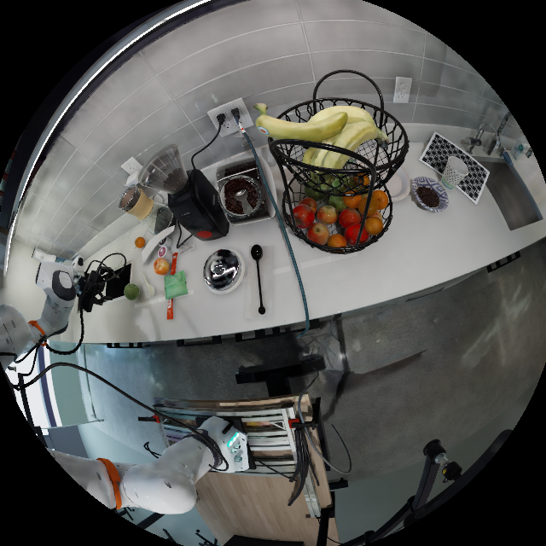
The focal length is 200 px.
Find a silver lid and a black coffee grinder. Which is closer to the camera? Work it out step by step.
Silver lid: at (224, 271), depth ≈ 58.5 cm
Black coffee grinder: at (188, 186), depth ≈ 47.3 cm
Compare the depths: 47.3 < 58.5
Closer to the camera: black coffee grinder
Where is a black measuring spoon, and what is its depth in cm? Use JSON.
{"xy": [254, 254], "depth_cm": 60.6}
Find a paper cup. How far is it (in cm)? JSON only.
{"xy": [453, 171], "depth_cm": 40.5}
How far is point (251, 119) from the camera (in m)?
0.497
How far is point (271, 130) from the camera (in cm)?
27.3
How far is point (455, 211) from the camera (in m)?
0.472
